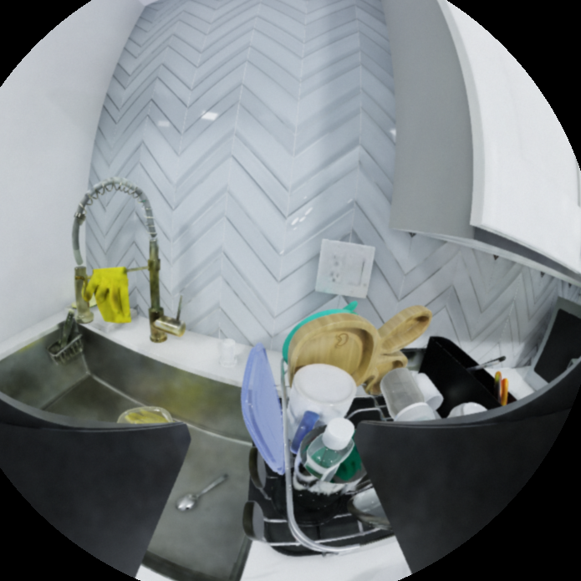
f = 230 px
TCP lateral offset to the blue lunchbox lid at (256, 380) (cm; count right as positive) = -1.4
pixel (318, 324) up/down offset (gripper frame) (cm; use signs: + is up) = -2.7
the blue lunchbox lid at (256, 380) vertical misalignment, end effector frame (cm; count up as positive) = -5.2
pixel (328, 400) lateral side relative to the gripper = right
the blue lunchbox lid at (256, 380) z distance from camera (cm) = 19.5
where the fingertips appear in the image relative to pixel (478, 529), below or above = above
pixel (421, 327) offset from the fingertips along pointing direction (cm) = 22.5
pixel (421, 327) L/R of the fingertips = right
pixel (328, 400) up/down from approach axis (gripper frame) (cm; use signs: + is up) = -10.1
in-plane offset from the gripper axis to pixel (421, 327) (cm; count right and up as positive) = [25.0, -6.0]
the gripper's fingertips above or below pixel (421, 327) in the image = below
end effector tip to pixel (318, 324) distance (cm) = 19.7
